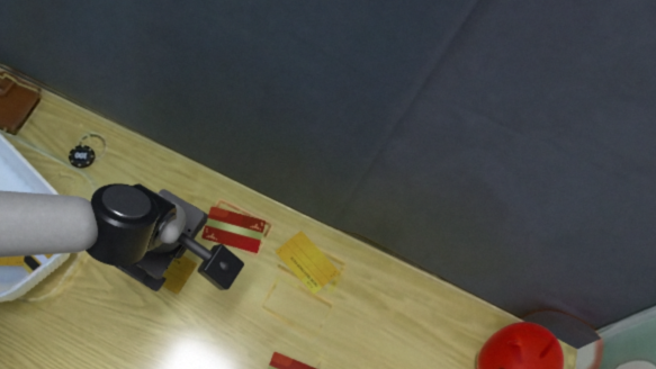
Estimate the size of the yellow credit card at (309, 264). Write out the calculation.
True size ≈ 8.6 cm
Opposite edges: (288, 240), (326, 283)
Apparent size = √((326 − 288)² + (283 − 240)²) = 57 px
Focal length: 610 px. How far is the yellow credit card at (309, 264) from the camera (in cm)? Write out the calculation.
Distance from the camera = focal length × true size ÷ apparent size = 610 × 8.6 ÷ 57 = 92.0 cm
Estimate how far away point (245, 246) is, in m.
0.908
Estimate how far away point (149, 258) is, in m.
0.739
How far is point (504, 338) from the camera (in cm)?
82.6
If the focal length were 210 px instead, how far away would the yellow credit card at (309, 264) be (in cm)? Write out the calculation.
Distance from the camera = focal length × true size ÷ apparent size = 210 × 8.6 ÷ 57 = 31.7 cm
